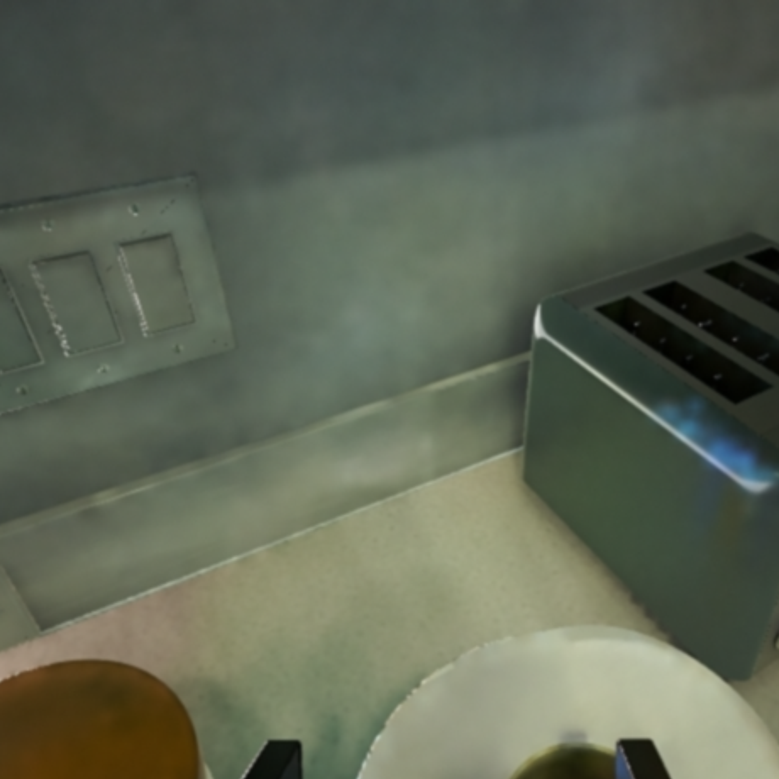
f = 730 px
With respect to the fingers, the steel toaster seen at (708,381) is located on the right.
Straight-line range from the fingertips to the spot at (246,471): 17.6 in.
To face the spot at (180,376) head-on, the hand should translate 8.2 in left and 3.7 in up.
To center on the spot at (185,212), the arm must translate left.
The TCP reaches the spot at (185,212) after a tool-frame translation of 7.1 in left, 7.6 in up and 11.5 in forward.
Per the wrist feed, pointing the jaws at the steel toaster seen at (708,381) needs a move up.
